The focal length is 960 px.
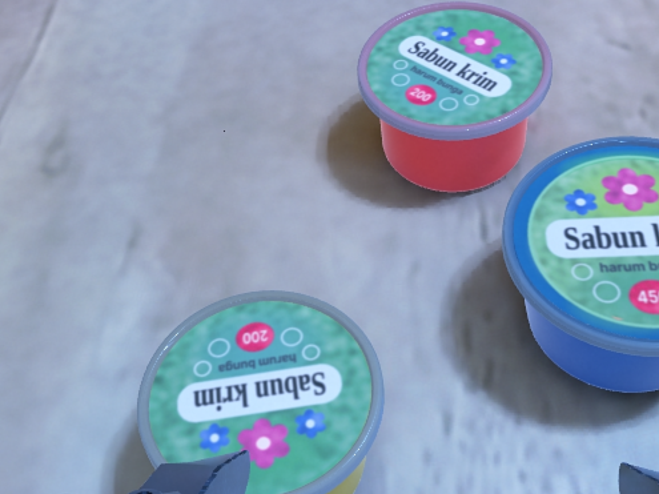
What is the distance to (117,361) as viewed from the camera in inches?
18.22

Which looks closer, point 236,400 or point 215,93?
point 236,400

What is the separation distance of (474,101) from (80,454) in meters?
0.25

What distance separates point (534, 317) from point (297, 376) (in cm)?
11.1

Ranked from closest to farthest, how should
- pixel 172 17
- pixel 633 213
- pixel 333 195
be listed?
1. pixel 633 213
2. pixel 333 195
3. pixel 172 17

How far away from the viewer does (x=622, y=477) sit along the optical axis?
0.22 meters

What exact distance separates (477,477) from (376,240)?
138 millimetres

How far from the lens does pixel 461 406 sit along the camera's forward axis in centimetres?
43.0

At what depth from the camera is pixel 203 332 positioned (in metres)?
0.40

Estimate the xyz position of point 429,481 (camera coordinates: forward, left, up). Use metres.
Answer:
(0.409, -0.042, -0.100)

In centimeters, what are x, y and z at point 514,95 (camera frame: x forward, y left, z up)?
(47.0, -9.0, 7.4)

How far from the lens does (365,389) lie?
1.233 feet

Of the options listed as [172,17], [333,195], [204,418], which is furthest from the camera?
[172,17]

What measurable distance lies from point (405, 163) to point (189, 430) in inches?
7.80

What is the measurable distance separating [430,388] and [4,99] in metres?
0.33

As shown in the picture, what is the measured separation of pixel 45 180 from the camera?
1.785 ft

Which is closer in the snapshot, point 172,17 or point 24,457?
point 24,457

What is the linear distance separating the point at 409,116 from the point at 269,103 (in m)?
0.12

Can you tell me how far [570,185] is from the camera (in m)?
0.42

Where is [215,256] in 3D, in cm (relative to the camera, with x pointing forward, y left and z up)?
(49.8, 5.9, -0.5)

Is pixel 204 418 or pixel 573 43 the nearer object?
pixel 204 418

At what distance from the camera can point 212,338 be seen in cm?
39.7

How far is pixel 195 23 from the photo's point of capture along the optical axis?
0.62m
